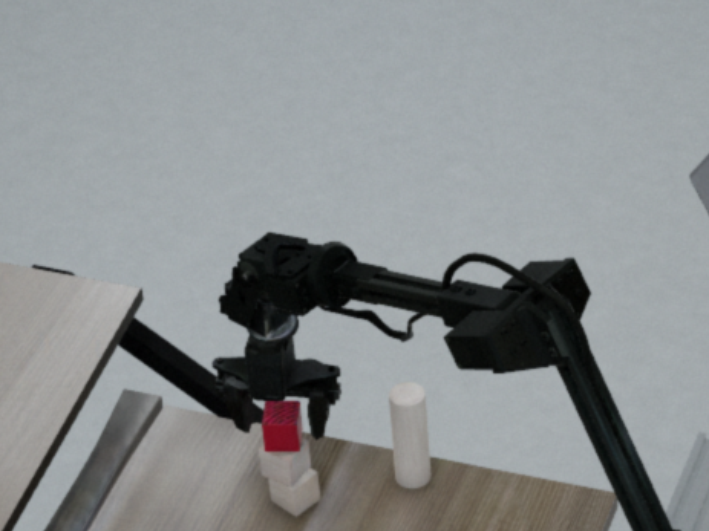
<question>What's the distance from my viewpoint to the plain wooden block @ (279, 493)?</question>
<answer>I'd say 2.51 m.</answer>
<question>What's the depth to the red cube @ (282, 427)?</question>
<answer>Roughly 2.47 m from the viewpoint.</answer>
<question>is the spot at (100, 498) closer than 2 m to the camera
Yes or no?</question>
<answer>No</answer>
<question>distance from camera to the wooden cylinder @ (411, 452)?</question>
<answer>Depth: 2.50 m.</answer>
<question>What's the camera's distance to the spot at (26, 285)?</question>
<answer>2.56 m.</answer>
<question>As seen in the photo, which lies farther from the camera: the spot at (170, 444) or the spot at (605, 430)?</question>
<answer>The spot at (170, 444) is further.</answer>
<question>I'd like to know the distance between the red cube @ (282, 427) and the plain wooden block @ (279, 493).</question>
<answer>The distance is about 0.07 m.</answer>
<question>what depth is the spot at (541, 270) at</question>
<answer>The depth is 2.22 m.</answer>
